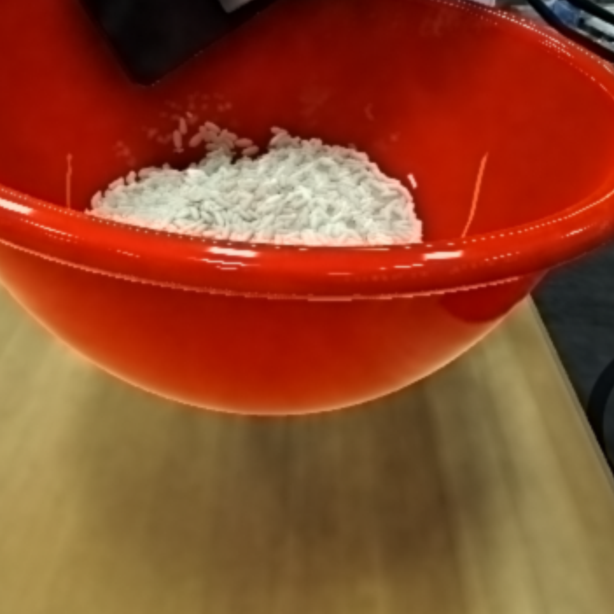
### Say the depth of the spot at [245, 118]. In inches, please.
5.3

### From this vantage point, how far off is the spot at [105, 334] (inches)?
2.5

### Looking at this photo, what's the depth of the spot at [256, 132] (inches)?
5.4

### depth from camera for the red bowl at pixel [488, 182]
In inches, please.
4.4

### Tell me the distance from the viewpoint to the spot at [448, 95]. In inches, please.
4.7

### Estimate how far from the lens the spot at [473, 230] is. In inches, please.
4.4

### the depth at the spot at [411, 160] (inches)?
5.0

